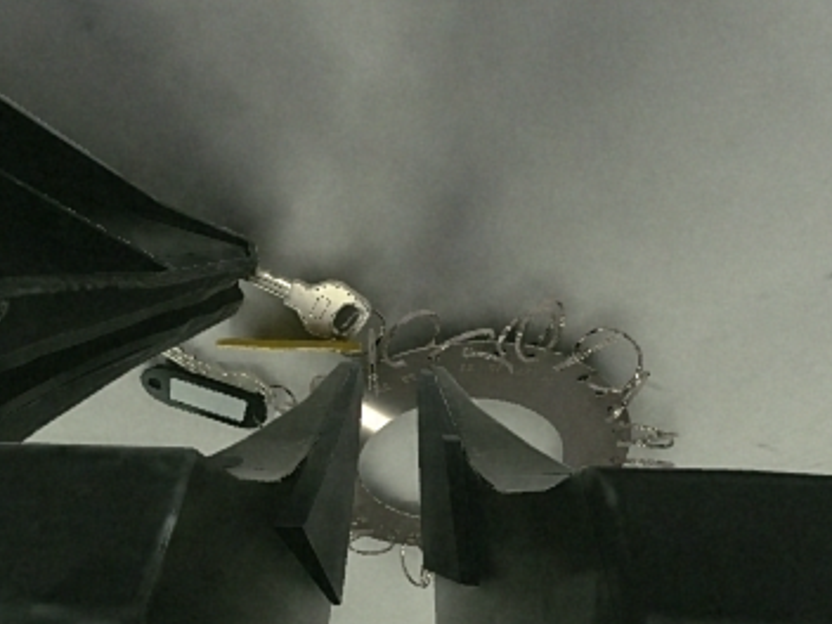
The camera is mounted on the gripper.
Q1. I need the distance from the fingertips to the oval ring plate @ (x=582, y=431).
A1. Approx. 9.8 cm.

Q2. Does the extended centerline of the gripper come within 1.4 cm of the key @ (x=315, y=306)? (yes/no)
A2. No.

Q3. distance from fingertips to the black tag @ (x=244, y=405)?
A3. Approx. 7.8 cm.

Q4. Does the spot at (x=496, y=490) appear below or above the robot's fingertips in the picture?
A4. Below.

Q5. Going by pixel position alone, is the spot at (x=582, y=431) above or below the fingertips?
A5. Below.

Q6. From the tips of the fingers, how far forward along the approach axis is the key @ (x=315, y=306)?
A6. Approx. 2.2 cm.

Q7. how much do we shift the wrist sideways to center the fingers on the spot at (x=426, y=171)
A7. Right: 0.9 cm.

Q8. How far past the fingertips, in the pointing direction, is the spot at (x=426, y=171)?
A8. Approx. 4.3 cm.

